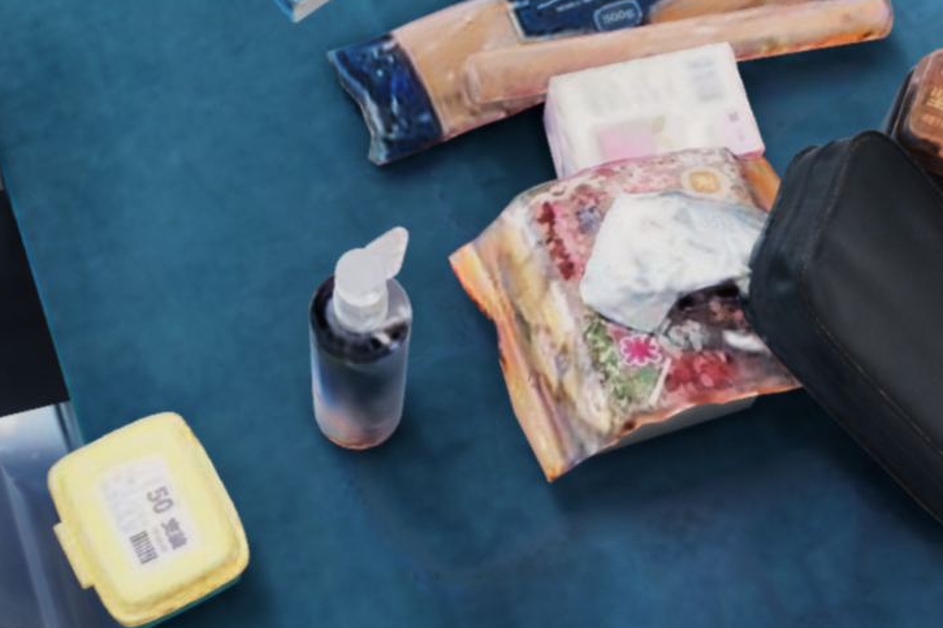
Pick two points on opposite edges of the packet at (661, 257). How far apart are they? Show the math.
True size ≈ 7.5 cm
Endpoints: (595, 240), (748, 281)
Apparent size = √((748 - 595)² + (281 - 240)²) = 158 px
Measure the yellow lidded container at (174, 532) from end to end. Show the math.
True size ≈ 9.3 cm
Endpoints: (103, 436), (188, 608)
Apparent size = √((188 - 103)² + (608 - 436)²) = 192 px
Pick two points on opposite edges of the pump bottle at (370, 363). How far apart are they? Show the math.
True size ≈ 4.6 cm
Endpoints: (310, 358), (406, 366)
Apparent size = √((406 - 310)² + (366 - 358)²) = 96 px
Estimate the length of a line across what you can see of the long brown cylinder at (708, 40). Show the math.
True size ≈ 23.6 cm
Endpoints: (467, 80), (891, 10)
Apparent size = √((891 - 467)² + (80 - 10)²) = 430 px
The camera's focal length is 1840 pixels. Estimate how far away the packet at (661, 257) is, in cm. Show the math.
Depth = focal length × true size / apparent size = 1840 × 7.5 / 158 = 87.3 cm
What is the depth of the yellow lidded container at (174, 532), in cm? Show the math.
Depth = focal length × true size / apparent size = 1840 × 9.3 / 192 = 89.1 cm
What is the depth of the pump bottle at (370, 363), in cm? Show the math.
Depth = focal length × true size / apparent size = 1840 × 4.6 / 96 = 88.2 cm
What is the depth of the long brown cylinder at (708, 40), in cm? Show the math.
Depth = focal length × true size / apparent size = 1840 × 23.6 / 430 = 101.0 cm
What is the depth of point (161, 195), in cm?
99.6
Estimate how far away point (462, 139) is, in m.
1.008
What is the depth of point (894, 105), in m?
0.914
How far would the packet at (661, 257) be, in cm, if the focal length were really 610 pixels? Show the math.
Depth = focal length × true size / apparent size = 610 × 7.5 / 158 = 29.0 cm
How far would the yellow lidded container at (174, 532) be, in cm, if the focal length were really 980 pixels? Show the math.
Depth = focal length × true size / apparent size = 980 × 9.3 / 192 = 47.5 cm
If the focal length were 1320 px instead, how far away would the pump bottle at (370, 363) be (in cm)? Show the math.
Depth = focal length × true size / apparent size = 1320 × 4.6 / 96 = 63.2 cm
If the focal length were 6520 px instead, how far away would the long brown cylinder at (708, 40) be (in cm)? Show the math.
Depth = focal length × true size / apparent size = 6520 × 23.6 / 430 = 357.8 cm
